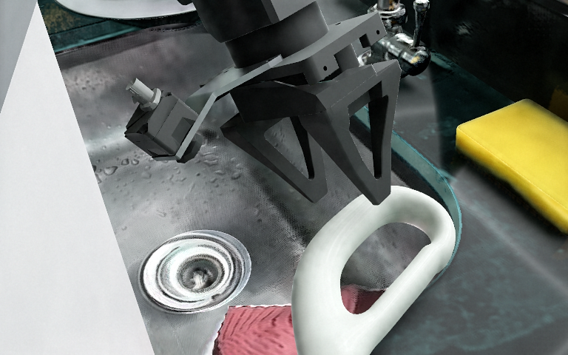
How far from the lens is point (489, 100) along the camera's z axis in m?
0.50

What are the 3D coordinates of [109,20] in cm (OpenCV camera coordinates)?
(-18.7, -16.8, 64.2)

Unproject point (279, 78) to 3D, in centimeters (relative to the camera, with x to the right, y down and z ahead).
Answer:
(-0.3, -6.3, 38.5)

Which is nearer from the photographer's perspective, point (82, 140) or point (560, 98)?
point (82, 140)

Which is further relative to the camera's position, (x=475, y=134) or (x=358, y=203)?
(x=475, y=134)

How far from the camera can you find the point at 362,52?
0.57 m

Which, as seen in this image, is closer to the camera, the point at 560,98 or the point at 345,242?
the point at 345,242

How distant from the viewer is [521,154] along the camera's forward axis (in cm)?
41.1

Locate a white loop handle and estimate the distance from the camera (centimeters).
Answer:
(346, 331), 29.9 centimeters

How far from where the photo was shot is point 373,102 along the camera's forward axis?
343mm

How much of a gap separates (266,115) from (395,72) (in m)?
0.07

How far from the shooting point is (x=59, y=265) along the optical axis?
0.546ft

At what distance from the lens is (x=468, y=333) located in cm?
33.2

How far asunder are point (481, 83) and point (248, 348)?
298 mm

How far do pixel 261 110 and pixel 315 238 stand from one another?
0.269ft

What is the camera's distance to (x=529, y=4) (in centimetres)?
45.0

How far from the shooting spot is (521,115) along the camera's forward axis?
446mm

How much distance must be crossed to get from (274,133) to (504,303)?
382 mm
